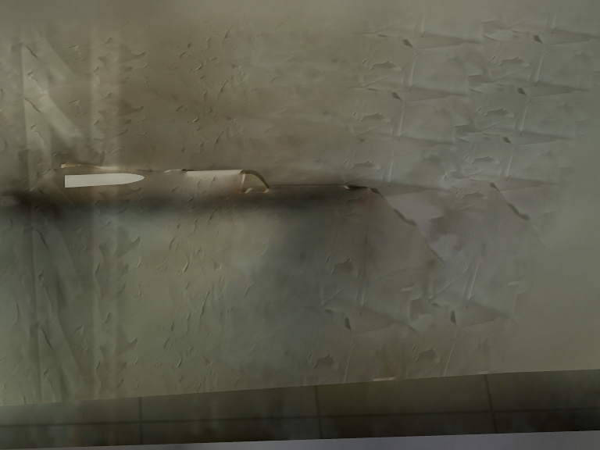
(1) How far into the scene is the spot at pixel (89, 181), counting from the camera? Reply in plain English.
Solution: Approximately 3.04 m.
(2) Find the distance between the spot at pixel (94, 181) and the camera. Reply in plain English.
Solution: 3.04 m from the camera.
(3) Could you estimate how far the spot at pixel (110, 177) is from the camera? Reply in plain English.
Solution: The camera is 3.04 m from the spot at pixel (110, 177).
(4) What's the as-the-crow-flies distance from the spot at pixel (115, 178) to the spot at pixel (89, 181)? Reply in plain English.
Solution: About 0.05 m, straight-line.
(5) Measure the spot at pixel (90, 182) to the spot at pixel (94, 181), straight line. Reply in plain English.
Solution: Around 0.01 m.
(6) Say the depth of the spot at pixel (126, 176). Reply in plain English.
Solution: The camera is 3.04 m from the spot at pixel (126, 176).
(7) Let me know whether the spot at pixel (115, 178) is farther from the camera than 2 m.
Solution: Yes.
